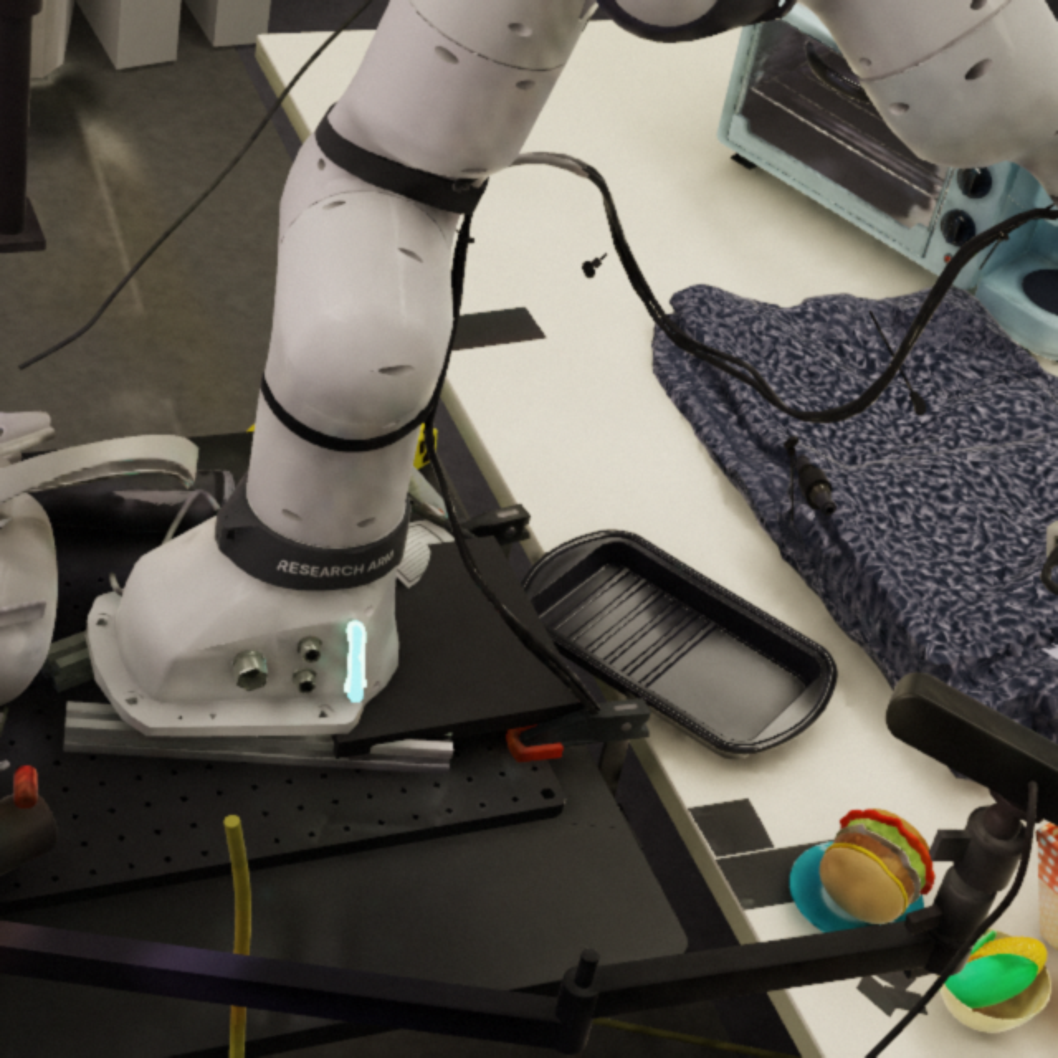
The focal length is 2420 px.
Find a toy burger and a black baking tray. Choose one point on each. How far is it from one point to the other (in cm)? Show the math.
Toy burger: pixel (858, 876), depth ~ 168.3 cm
Black baking tray: pixel (680, 650), depth ~ 191.6 cm
Difference in the image plane ~ 18.2 cm
Depth difference = 191.6 - 168.3 = 23.3 cm
Total distance = sqrt(difference in the image plane**2 + depth difference**2) = sqrt(18.2**2 + 23.3**2) = 29.6 cm
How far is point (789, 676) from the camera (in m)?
1.92
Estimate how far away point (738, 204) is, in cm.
244.8
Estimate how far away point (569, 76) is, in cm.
258.8
